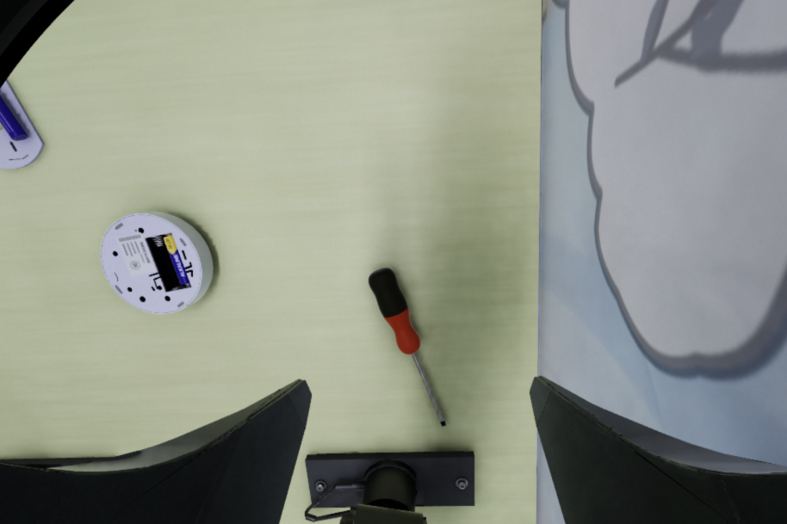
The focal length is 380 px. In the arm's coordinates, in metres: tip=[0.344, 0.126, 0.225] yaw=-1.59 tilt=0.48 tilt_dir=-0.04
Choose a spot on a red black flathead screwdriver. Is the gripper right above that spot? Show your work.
Red black flathead screwdriver: pixel (390, 308)
Spot straight below the gripper: (420, 253)
Error right in the image ≈ -0.032 m
Error up in the image ≈ -0.051 m
Image right, in the arm's axes = (cos(yaw), sin(yaw)) = (cos(-1.59), sin(-1.59)) = (-0.019, -1.000)
Image up, in the arm's axes = (-sin(yaw), cos(yaw)) = (1.000, -0.019)
Move = error right × image right + error up × image up = -0.032 × (-0.019, -1.000) + (-0.051) × (1.000, -0.019) = (-0.050, 0.033) m
New position = tip + move = (0.344, 0.126) + (-0.050, 0.033) = (0.294, 0.159) m
Distance to move = √((-0.050)² + 0.033²) = 0.060 m
Lined up (within 0.02 m)? 0.060 ≥ 0.02, so no
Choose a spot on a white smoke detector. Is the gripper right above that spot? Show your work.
White smoke detector: pixel (130, 246)
Spot straight below the gripper: (420, 253)
Error right in the image ≈ -0.288 m
Error up in the image ≈ 0.023 m
Image right, in the arm's axes = (cos(yaw), sin(yaw)) = (cos(-1.59), sin(-1.59)) = (-0.019, -1.000)
Image up, in the arm's axes = (-sin(yaw), cos(yaw)) = (1.000, -0.019)
Move = error right × image right + error up × image up = -0.288 × (-0.019, -1.000) + 0.023 × (1.000, -0.019) = (0.028, 0.288) m
New position = tip + move = (0.344, 0.126) + (0.028, 0.288) = (0.372, 0.414) m
Distance to move = √(0.028² + 0.288²) = 0.289 m
Lined up (within 0.02 m)? 0.289 ≥ 0.02, so no
